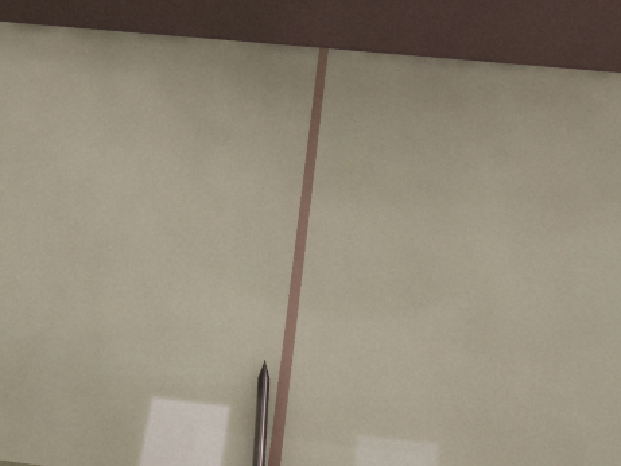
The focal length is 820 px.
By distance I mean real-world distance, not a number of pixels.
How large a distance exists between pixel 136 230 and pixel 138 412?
0.053 m

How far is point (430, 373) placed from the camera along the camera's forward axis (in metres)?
0.215

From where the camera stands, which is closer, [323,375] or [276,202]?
[323,375]

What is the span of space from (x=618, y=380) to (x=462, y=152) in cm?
7.8

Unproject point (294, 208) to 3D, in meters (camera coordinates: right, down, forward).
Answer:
(-0.005, -0.007, 0.237)

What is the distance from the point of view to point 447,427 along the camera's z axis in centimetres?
20.8

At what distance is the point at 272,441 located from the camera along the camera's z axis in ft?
0.671

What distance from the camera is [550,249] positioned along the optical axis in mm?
233

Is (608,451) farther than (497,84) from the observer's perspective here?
No

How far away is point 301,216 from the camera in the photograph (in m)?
0.235

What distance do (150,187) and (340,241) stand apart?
58 mm

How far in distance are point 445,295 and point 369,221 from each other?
0.099ft

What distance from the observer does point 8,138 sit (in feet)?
0.806

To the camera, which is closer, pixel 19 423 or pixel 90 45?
pixel 19 423

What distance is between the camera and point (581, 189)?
0.795 feet

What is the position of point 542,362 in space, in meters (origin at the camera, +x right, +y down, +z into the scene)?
(0.060, 0.034, 0.217)

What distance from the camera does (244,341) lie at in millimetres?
217
